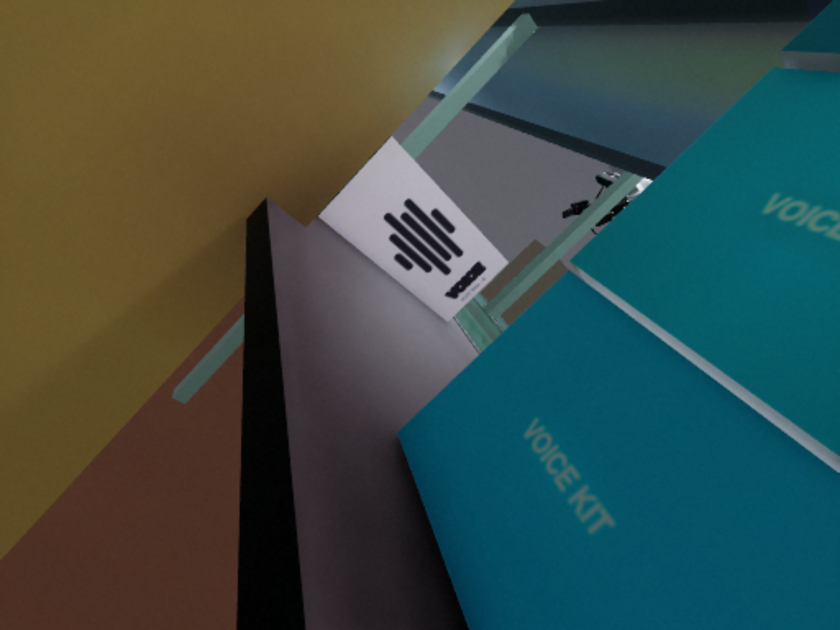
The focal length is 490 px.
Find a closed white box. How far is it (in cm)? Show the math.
Position in the image: (424, 260)
Endpoints: (381, 267), (450, 198)
Size in pixels = sqrt((450 - 381)**2 + (267 - 198)**2) = 98 px
Actual size ~ 10.8 cm
Depth = focal length * actual size / size in pixels = 490 * 10.8 / 98 = 54.0 cm
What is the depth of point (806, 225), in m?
0.152
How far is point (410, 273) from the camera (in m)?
0.578
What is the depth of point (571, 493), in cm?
15.9
